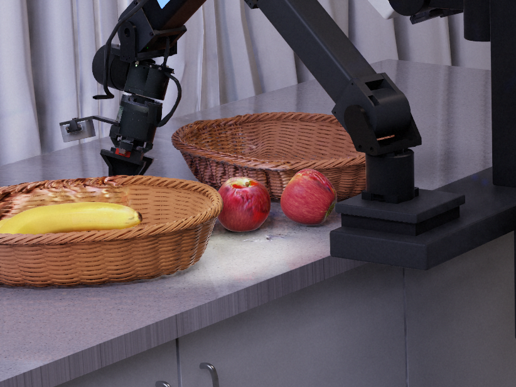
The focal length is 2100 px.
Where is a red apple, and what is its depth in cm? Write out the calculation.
Pixel: (311, 189)
Edges: (293, 221), (324, 175)
Size in pixels = √((324 − 293)² + (221 − 175)²) = 55 px
True size ≈ 7.5 cm
Distance from the camera = focal length × true size ÷ size in pixels = 2100 × 7.5 ÷ 55 = 286.4 cm
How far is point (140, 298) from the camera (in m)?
2.572
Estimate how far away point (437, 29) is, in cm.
418.7
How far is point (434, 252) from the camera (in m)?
2.546
